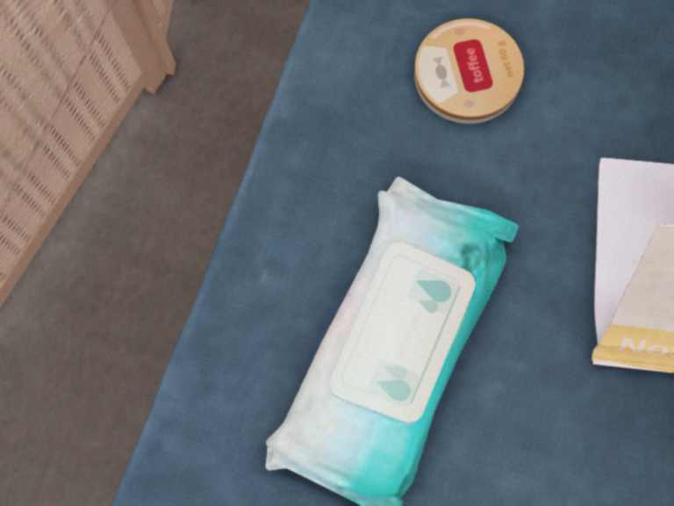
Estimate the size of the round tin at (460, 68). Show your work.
True size ≈ 7.9 cm
Edge pixels: (414, 68), (523, 68)
Size in the image = 523 − 414 = 109 px
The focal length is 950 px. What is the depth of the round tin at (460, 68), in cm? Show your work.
Distance = focal length × true size ÷ size in the image = 950 × 7.9 ÷ 109 = 68.9 cm
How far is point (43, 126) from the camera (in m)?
1.238
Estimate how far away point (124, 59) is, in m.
1.359
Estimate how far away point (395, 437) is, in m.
0.582
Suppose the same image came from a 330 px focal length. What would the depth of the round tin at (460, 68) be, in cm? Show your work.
Distance = focal length × true size ÷ size in the image = 330 × 7.9 ÷ 109 = 23.9 cm
